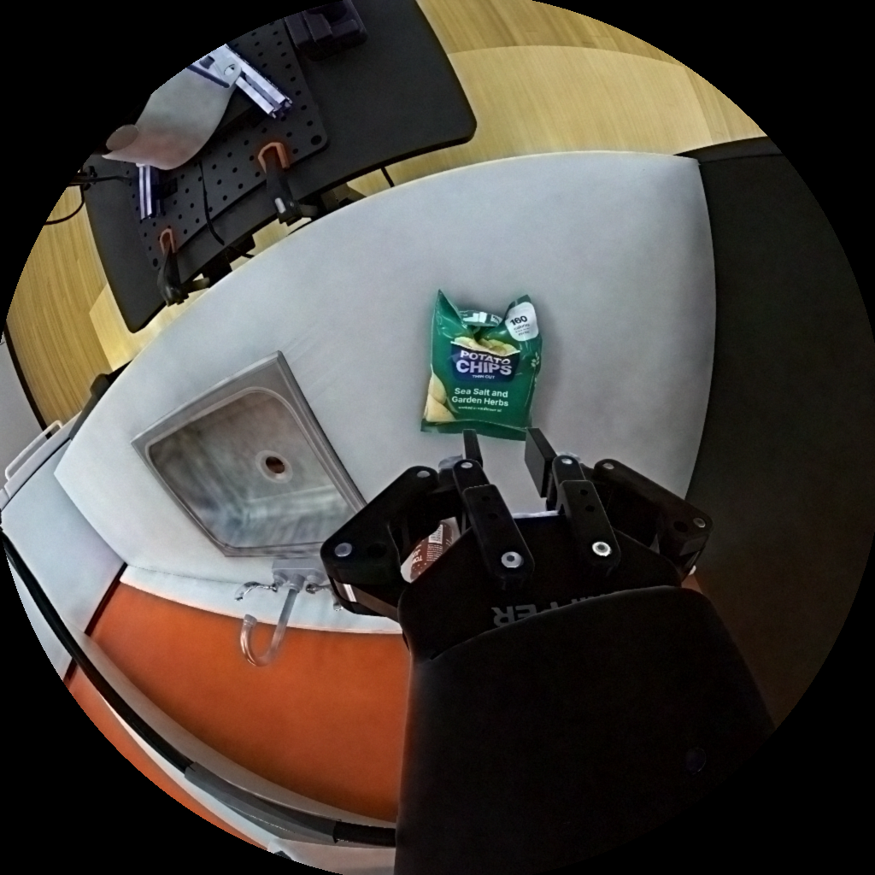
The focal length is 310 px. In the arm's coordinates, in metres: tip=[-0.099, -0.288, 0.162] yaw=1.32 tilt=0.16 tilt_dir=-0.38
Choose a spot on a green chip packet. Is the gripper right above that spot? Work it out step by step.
Green chip packet: pixel (465, 349)
Spot straight below the gripper: (483, 366)
Offset right in the image ≈ -0.017 m
Offset up in the image ≈ 0.018 m
Image right, in the arm's axes = (cos(yaw), sin(yaw)) = (cos(1.32), sin(1.32)) = (0.248, 0.969)
Image up, in the arm's axes = (-sin(yaw), cos(yaw)) = (-0.969, 0.248)
Move = offset right × image right + offset up × image up = -0.017 × (0.248, 0.969) + 0.018 × (-0.969, 0.248) = (-0.022, -0.012) m
Target = tip + move = (-0.099, -0.288) + (-0.022, -0.012) = (-0.121, -0.300) m
Length of the move = √((-0.022)² + (-0.012)²) = 0.025 m
Lined up (within 0.02 m)? 0.025 ≥ 0.02, so no
